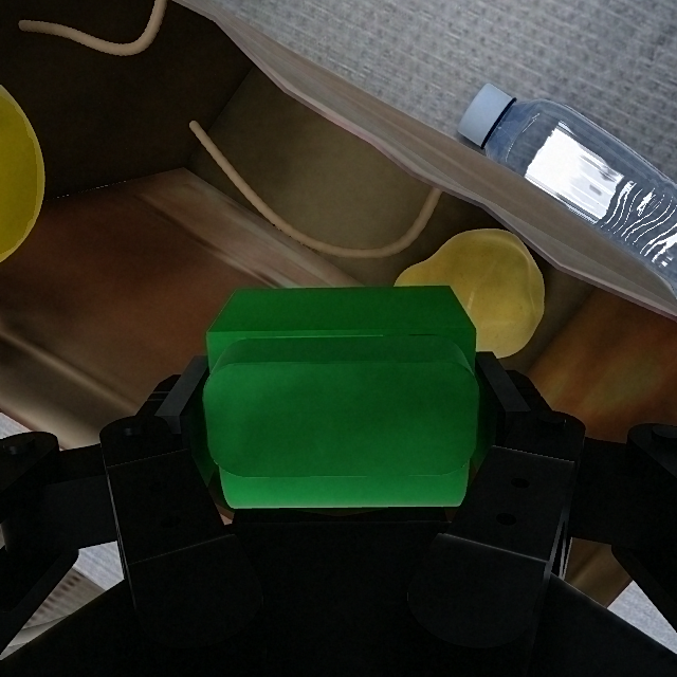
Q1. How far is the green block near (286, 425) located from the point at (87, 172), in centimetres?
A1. 27.0 centimetres

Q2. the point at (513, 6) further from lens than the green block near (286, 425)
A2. Yes

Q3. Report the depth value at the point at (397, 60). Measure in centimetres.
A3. 40.0 centimetres

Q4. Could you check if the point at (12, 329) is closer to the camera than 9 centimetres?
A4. No

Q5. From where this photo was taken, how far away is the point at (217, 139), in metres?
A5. 0.440 metres

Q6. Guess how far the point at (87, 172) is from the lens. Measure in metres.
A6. 0.338 metres

